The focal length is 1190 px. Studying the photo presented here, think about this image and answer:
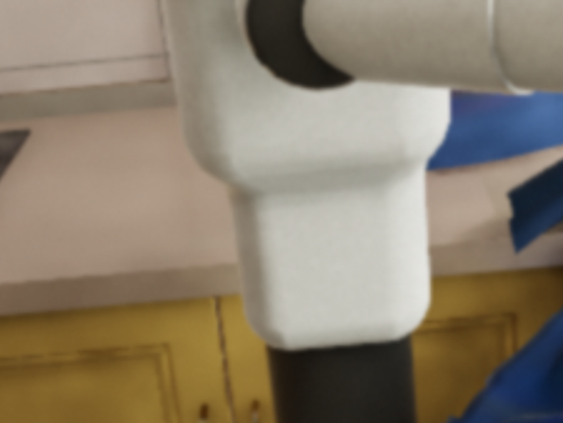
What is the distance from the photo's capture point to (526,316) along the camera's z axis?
53.41 inches

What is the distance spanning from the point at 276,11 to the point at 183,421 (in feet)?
2.761

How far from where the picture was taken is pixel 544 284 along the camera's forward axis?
1.341 metres

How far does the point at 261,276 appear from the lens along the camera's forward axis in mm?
937

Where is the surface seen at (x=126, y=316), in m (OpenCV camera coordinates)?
(-0.176, 0.120, 1.363)

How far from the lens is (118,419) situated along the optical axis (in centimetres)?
141.5

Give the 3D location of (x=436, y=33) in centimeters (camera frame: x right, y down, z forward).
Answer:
(7.9, -9.1, 61.1)

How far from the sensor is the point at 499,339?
1.376 metres

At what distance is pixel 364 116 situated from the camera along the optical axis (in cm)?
84.1

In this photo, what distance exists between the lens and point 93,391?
4.599ft

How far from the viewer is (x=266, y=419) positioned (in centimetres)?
141.1

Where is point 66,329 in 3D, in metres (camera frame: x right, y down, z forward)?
(-0.245, 0.134, 1.370)

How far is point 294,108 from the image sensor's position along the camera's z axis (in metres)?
0.840
